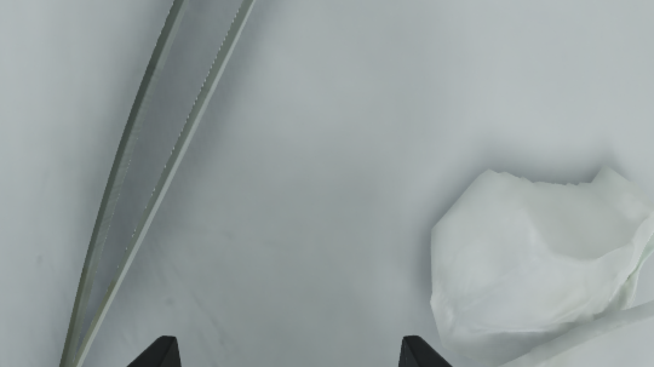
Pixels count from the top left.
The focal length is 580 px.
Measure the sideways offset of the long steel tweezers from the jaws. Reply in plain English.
The TCP must translate sideways to align with the long steel tweezers, by 1.5 inches left.
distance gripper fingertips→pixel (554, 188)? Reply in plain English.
The straight-line distance between the gripper tips and pixel (554, 188) is 3.7 inches.
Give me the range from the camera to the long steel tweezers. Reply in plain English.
The estimated depth of the long steel tweezers from the camera is 5.7 inches.
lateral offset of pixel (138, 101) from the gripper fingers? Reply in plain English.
Seen from the wrist camera, pixel (138, 101) is offset from the fingertips by 1.5 inches left.
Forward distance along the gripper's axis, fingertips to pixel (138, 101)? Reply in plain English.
Pixel (138, 101) lies ahead of the gripper tips, along the gripper axis, by 2.2 inches.
